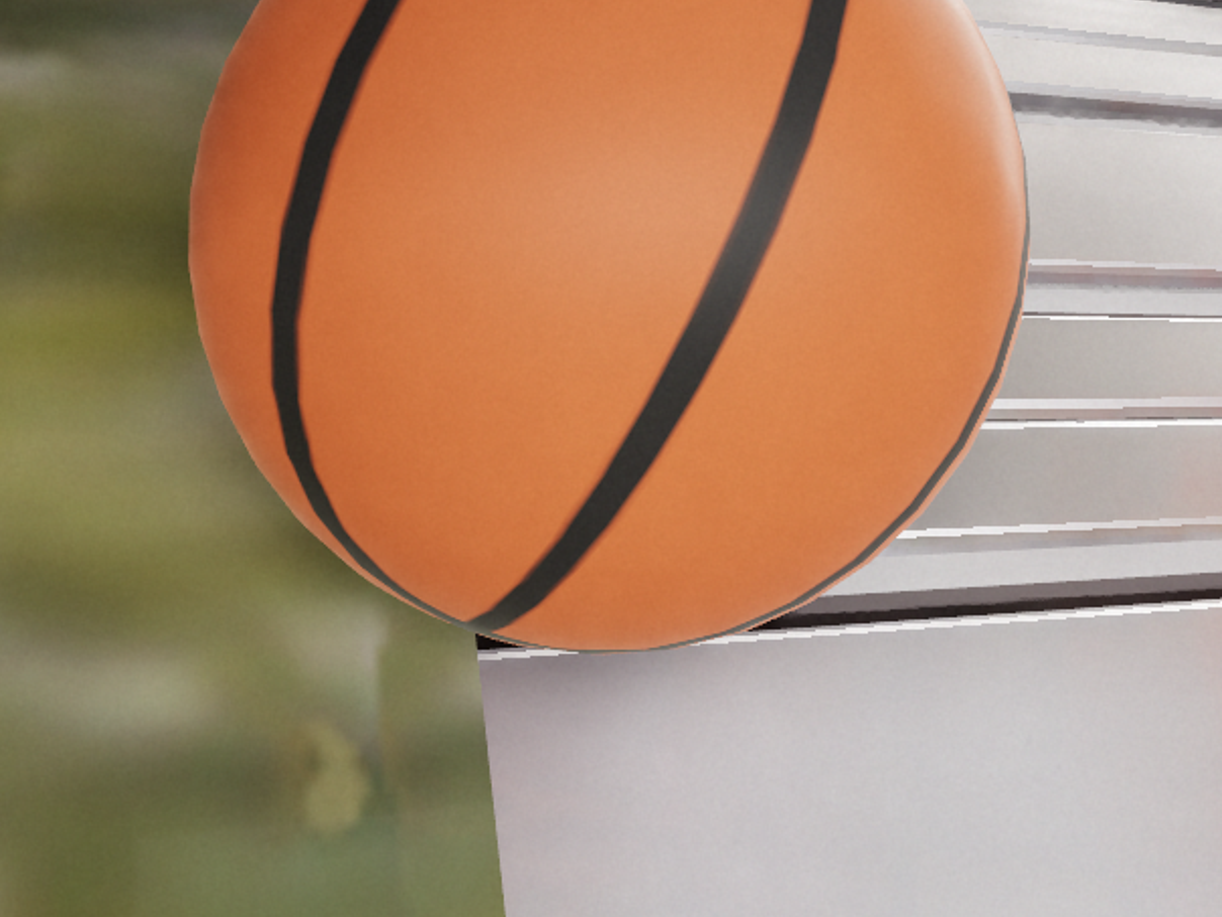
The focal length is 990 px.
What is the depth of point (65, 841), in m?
0.074
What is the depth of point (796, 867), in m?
0.084
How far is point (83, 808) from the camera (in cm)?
7.5
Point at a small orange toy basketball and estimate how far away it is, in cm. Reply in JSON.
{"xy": [733, 199], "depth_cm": 4.9}
